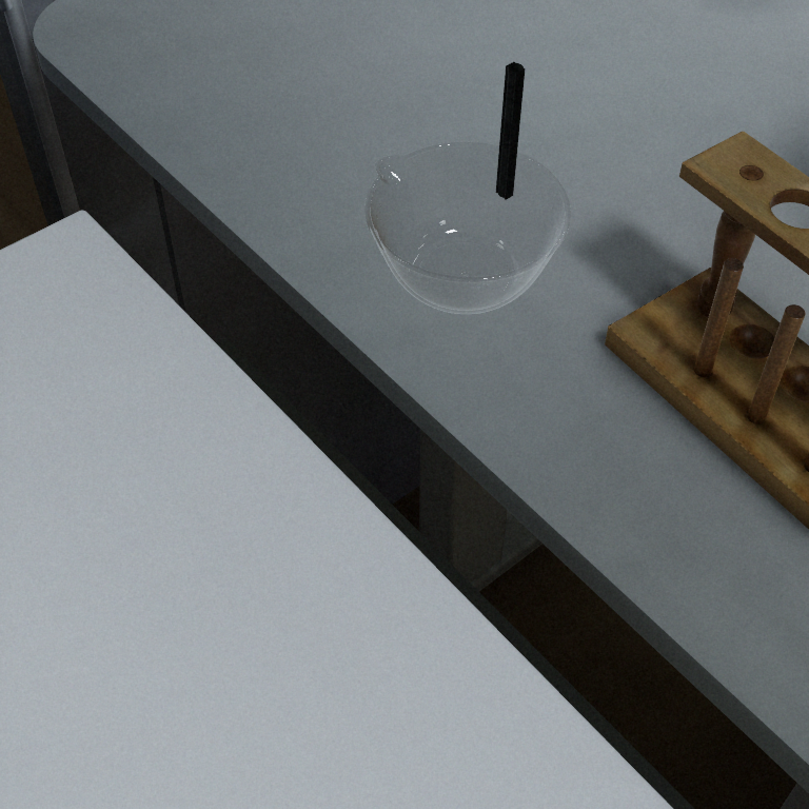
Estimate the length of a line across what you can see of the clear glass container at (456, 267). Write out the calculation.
Physical span ≈ 8.7 cm
Edges: (379, 247), (568, 202)
Span in the image = √((568 - 379)² + (247 - 202)²) = 194 px
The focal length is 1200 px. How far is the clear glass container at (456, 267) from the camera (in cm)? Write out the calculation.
Distance from the camera = focal length · physical span / span in the image = 1200 · 8.7 / 194 = 53.8 cm
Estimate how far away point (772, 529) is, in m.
0.46
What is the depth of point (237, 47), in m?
0.66
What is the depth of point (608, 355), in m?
0.52
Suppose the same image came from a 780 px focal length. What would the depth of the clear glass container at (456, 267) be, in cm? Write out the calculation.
Distance from the camera = focal length · physical span / span in the image = 780 · 8.7 / 194 = 35.0 cm
